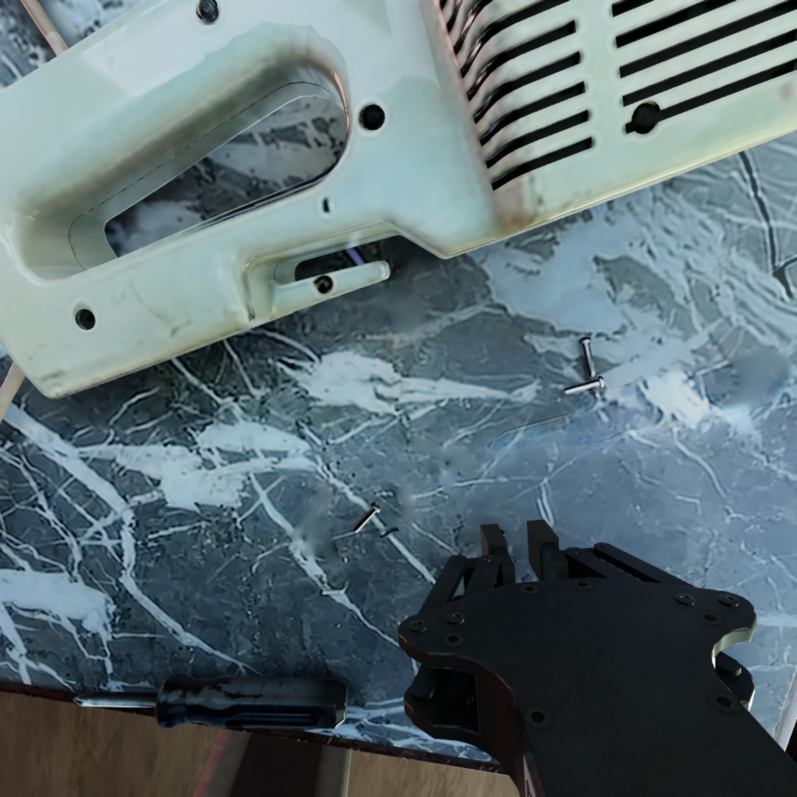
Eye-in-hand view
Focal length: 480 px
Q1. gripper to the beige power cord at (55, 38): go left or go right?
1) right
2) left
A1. 2)

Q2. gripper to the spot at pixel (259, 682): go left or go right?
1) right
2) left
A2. 2)

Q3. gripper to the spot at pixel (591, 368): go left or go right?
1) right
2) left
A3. 1)

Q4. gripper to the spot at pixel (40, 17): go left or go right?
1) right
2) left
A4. 2)

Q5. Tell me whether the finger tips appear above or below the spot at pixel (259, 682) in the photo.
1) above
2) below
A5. 1)

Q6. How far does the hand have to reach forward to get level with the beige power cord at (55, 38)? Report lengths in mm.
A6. 15 mm.

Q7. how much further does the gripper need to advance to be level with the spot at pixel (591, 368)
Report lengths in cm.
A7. 1.8 cm.

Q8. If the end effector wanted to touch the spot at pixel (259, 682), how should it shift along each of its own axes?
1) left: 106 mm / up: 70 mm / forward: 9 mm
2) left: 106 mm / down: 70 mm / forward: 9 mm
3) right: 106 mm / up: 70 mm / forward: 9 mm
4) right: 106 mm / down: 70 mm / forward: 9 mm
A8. 2)

